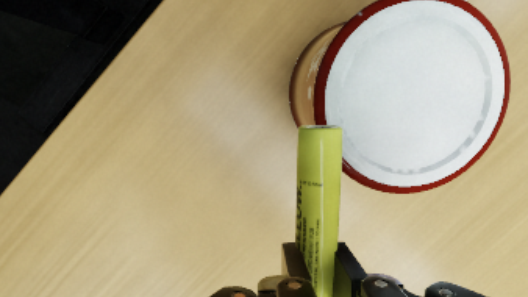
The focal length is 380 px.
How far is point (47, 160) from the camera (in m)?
0.270
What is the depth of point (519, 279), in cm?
30.7
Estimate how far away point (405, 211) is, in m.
0.290
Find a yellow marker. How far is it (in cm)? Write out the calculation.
Pixel: (314, 207)
Endpoints: (295, 221), (338, 222)
Size in the image = √((338 − 295)² + (222 − 221)²) = 43 px
Actual size ≈ 1.7 cm
Distance from the camera = focal length × actual size ÷ size in the image = 380 × 1.7 ÷ 43 = 15.0 cm
